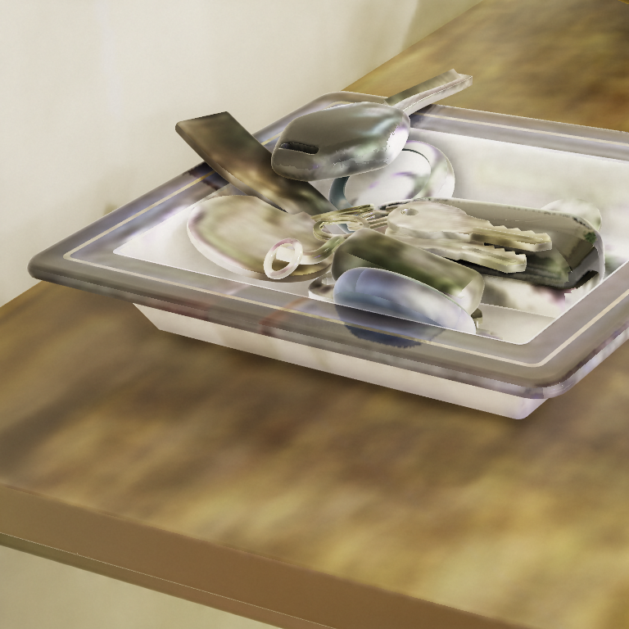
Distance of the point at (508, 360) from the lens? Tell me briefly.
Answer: I'd say 431 mm.
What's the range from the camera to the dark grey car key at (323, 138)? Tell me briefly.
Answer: It's 540 mm away.
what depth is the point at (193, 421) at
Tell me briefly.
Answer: About 475 mm from the camera.
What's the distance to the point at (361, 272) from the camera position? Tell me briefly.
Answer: Estimated at 461 mm.
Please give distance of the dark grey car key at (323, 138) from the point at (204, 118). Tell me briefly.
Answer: Close to 47 mm.
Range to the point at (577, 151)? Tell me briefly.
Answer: That's 540 mm.
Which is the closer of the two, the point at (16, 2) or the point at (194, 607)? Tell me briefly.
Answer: The point at (16, 2) is the nearer one.
